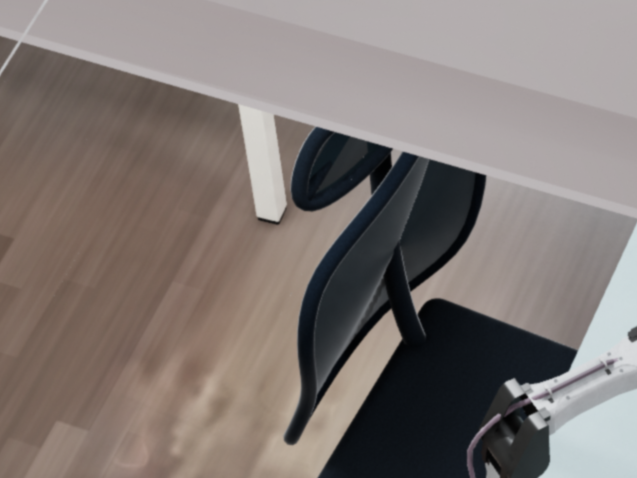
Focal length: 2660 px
### Pixel (392,120) or the table at (257,127), farther from camera?
table at (257,127)

### Checking: how far is pixel (392,120) from pixel (251,235) (centimetres)? Just the number.
332

### From where the camera sits, does pixel (527,119) lie nearer than pixel (403,354)? Yes or no?
Yes.

